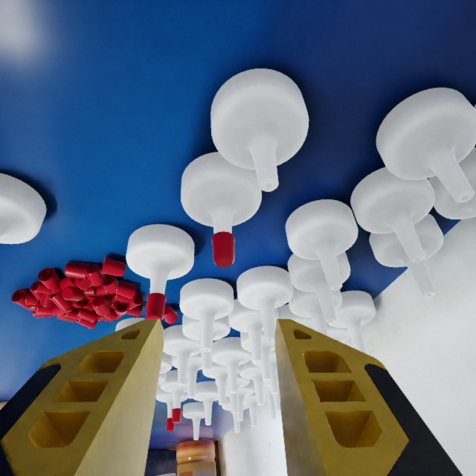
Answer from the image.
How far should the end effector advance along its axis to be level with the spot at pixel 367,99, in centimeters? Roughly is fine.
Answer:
4 cm
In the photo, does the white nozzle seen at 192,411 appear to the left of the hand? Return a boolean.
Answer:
True
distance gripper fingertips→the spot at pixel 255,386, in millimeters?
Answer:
195 mm
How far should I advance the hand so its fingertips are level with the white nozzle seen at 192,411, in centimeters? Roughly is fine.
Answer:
12 cm
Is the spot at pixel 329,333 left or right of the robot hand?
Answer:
Right
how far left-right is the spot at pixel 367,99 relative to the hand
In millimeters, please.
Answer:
Right 51 mm
